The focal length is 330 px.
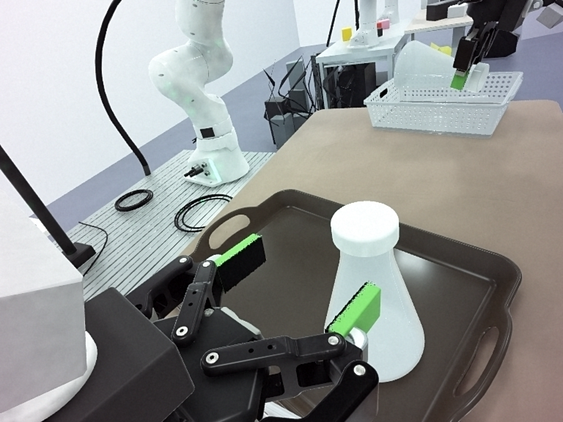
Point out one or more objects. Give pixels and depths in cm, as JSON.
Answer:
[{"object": "white basket", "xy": [478, 117], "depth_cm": 65.8}]

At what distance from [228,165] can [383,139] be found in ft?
1.533

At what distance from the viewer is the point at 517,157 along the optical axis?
603 millimetres

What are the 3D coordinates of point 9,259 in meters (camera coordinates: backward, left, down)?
(-0.074, 0.061, 0.011)

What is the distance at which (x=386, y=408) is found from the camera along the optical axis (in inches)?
12.05

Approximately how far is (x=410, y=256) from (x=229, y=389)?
369 mm

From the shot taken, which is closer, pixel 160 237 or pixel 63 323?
pixel 63 323

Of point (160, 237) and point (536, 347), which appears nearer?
point (536, 347)

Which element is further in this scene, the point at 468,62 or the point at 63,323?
the point at 468,62

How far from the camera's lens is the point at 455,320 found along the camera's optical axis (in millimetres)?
363

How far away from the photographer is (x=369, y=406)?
5.44 inches

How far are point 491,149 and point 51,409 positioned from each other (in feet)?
2.446

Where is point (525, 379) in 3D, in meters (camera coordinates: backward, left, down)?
(-0.306, -0.228, 0.157)

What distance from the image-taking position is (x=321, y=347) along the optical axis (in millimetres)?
154

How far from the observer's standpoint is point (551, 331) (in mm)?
337

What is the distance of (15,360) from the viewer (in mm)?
66

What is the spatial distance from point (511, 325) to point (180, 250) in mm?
670

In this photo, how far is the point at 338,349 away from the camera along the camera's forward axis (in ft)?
0.500
